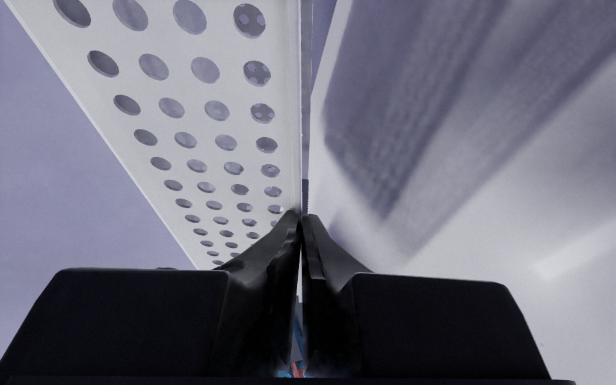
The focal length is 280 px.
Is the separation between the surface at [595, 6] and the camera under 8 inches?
yes
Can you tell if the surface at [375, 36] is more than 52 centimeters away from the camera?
no
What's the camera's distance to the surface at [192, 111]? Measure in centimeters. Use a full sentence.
The surface at [192, 111] appears at a camera distance of 10.0 centimeters.
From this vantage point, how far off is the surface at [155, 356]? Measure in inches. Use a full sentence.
The estimated depth of the surface at [155, 356] from the camera is 1.2 inches.
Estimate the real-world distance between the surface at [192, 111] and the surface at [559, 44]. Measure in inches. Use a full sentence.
In the real scene, the surface at [192, 111] and the surface at [559, 44] are separated by 7.1 inches, point to point.
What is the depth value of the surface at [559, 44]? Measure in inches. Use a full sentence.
The range from the camera to the surface at [559, 44] is 5.6 inches.
